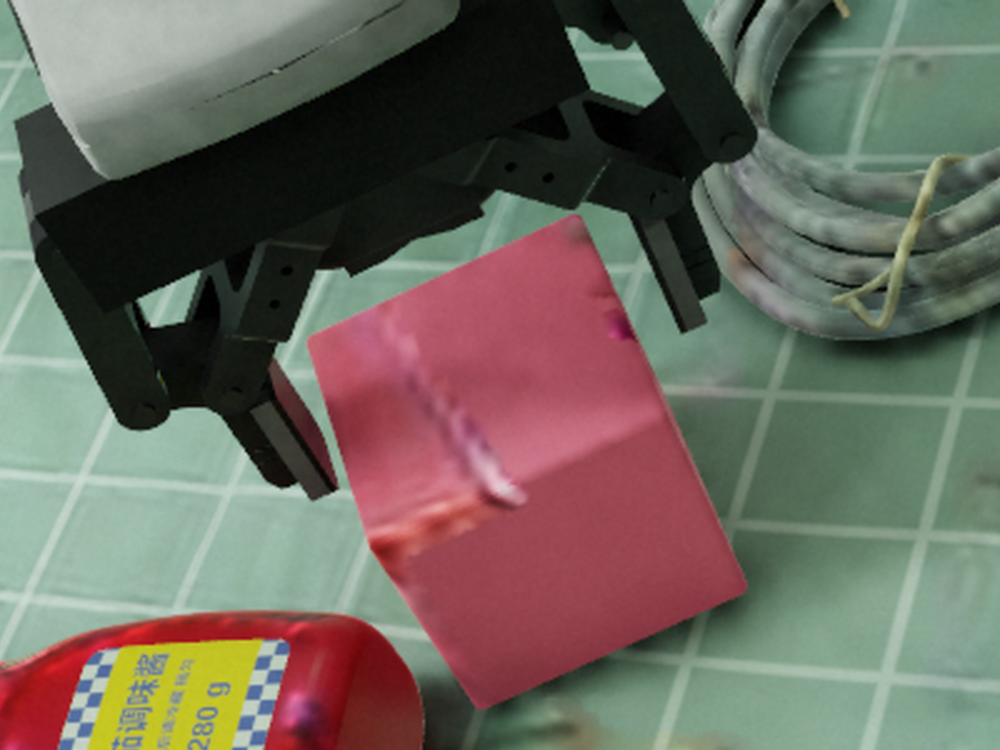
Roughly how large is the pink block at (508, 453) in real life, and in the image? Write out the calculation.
Real span ≈ 9.7 cm
Endpoints: (431, 280), (600, 657)
Span in pixels = √((600 - 431)² + (657 - 280)²) = 413 px
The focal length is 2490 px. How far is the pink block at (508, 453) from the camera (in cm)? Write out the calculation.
Depth = focal length × real span / span in pixels = 2490 × 9.7 / 413 = 58.5 cm
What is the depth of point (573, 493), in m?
0.546
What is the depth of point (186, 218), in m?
0.409
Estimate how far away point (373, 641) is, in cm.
56.7
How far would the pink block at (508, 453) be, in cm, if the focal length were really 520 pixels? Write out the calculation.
Depth = focal length × real span / span in pixels = 520 × 9.7 / 413 = 12.2 cm
